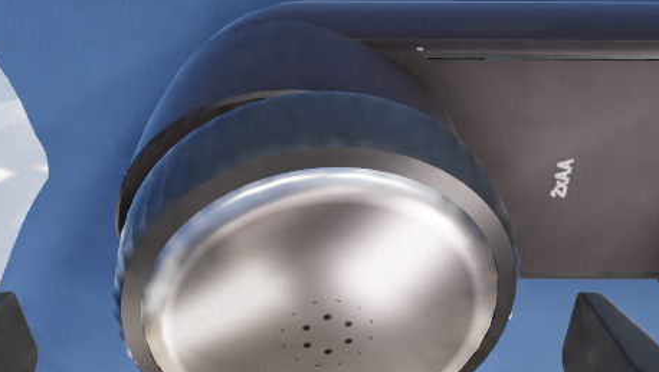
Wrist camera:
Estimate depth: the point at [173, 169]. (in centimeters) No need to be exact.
About 9 cm
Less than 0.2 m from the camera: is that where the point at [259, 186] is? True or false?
True
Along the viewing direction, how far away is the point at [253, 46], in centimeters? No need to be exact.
About 11 cm
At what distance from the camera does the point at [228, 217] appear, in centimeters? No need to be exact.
About 9 cm
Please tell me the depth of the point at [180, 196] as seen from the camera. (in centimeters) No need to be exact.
About 9 cm
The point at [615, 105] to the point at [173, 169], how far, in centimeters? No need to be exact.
About 7 cm
